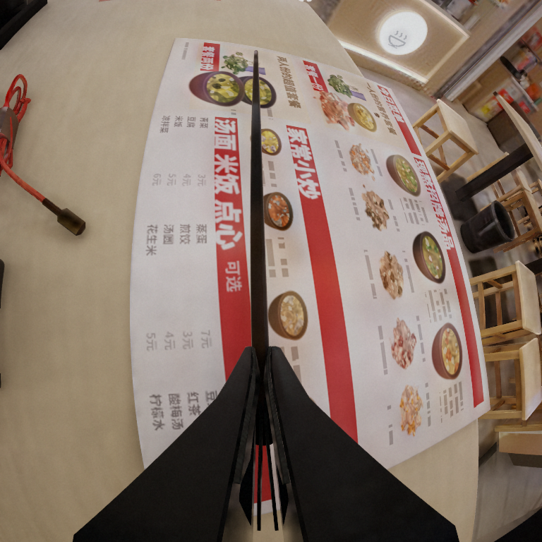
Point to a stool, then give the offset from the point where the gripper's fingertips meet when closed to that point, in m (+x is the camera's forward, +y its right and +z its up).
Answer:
(535, 427), offset (0.776, 1.524, -0.867)

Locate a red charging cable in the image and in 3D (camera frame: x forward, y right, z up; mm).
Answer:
(5, 115), at (115, -201, 118)

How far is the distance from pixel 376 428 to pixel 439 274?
0.144 meters

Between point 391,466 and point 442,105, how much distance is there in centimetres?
167.8

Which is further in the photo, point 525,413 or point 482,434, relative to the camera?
point 482,434

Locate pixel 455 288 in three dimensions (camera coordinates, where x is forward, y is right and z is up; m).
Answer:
(0.221, 0.175, -0.016)

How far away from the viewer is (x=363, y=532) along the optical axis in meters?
0.023

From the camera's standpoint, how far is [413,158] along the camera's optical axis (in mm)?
263

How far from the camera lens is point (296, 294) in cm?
16.8

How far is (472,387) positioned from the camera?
19.3 centimetres

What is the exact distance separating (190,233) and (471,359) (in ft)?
0.862

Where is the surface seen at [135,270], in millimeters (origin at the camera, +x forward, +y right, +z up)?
(142, -76, 0)

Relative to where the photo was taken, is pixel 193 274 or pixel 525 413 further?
pixel 525 413

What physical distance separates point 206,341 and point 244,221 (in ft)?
0.254

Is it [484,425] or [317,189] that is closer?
[317,189]

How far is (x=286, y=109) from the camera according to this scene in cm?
22.1

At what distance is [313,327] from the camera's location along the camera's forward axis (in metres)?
0.165

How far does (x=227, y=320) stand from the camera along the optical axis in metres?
0.151

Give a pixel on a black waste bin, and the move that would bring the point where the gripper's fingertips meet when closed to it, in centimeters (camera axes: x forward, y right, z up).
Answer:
[495, 219], offset (111.0, 129.5, 32.7)

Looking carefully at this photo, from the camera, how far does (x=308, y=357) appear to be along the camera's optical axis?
15.8cm
